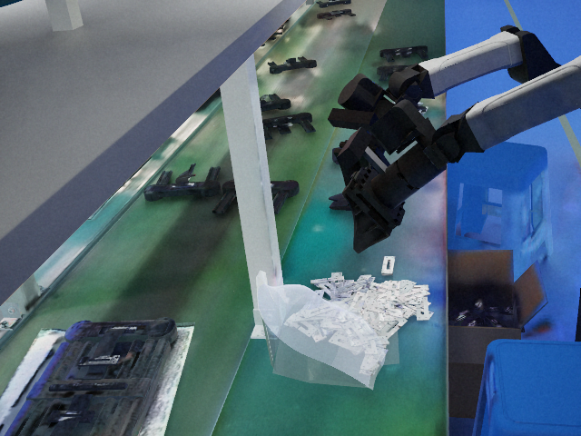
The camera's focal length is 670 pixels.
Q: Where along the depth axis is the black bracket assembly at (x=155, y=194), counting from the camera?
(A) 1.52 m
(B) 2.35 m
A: A
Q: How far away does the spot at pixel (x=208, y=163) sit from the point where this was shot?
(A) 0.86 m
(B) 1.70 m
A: B
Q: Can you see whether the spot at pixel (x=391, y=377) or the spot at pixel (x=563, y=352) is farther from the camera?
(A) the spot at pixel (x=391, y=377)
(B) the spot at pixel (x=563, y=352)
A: B
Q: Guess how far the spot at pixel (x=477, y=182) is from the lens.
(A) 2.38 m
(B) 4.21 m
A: A
